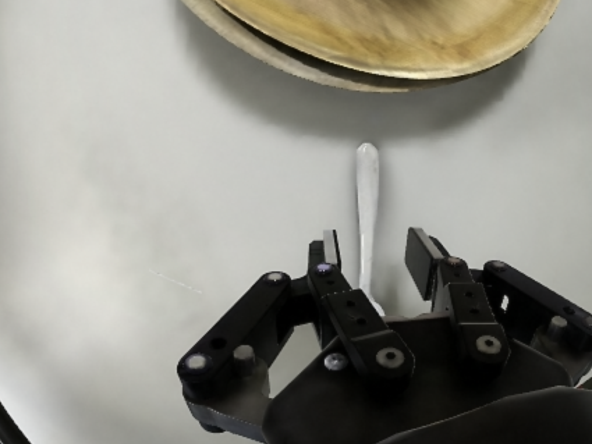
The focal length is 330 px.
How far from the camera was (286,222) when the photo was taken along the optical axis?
224 mm

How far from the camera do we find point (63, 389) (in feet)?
1.083

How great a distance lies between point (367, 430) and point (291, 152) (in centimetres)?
17.2

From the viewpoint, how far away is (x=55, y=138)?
21.0cm

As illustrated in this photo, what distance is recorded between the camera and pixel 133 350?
0.925ft

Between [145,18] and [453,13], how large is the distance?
194mm

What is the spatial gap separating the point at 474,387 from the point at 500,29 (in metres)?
0.173

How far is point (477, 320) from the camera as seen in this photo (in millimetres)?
80

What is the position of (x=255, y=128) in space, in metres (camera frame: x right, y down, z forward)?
(-0.026, -0.059, 0.202)

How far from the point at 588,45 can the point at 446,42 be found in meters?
0.155

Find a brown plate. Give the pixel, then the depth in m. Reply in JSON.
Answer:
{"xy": [308, 66], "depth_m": 0.148}

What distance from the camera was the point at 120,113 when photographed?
202 mm

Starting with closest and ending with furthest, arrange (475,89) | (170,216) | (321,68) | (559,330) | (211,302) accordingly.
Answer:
1. (559,330)
2. (321,68)
3. (475,89)
4. (170,216)
5. (211,302)

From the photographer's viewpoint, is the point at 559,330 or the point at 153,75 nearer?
the point at 559,330

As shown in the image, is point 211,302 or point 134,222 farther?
point 211,302

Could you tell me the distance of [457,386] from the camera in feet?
0.222

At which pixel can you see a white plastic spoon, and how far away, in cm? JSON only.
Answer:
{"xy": [372, 194], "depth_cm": 20.3}

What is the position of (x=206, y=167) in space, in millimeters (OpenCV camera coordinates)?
(-60, -36, 213)

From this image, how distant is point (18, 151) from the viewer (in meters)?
0.215
